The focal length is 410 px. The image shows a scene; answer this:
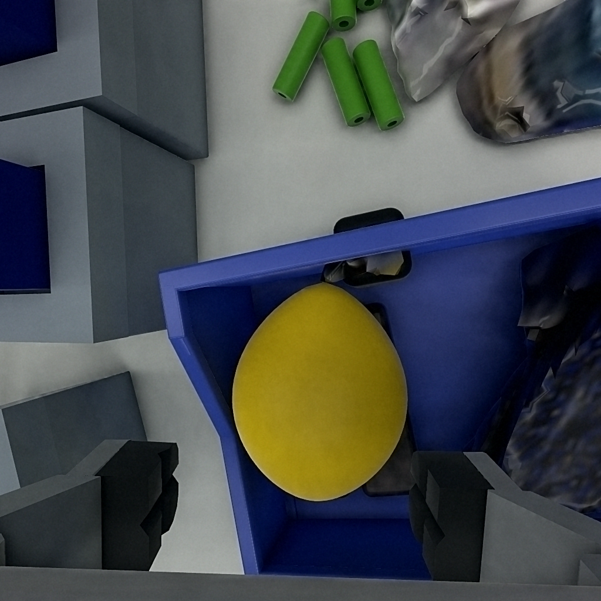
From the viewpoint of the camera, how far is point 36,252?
0.160 metres

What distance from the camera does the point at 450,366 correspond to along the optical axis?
0.641ft

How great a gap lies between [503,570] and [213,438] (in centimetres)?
19.3

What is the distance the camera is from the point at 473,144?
19.1cm

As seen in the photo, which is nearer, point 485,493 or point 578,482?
point 485,493

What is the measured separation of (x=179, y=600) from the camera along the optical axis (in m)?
0.035

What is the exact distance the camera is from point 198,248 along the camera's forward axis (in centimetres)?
23.5

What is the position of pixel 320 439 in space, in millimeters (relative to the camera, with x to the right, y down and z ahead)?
(6, 45, 130)

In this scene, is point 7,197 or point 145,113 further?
point 145,113

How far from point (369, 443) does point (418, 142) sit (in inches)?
5.65

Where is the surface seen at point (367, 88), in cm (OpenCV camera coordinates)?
(3.2, -10.1, 19.4)

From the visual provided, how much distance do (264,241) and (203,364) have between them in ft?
0.280

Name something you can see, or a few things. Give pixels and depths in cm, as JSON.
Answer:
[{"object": "green cylinder", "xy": [350, 89], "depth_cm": 19.4}, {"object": "yellow lemon", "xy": [351, 406], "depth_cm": 13.1}]

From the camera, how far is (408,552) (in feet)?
0.585

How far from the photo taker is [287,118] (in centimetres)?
21.6

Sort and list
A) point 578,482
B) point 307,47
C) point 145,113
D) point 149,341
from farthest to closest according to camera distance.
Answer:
1. point 149,341
2. point 307,47
3. point 145,113
4. point 578,482

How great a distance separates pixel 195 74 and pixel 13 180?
11.3 cm

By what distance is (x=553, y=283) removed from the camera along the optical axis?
158 mm
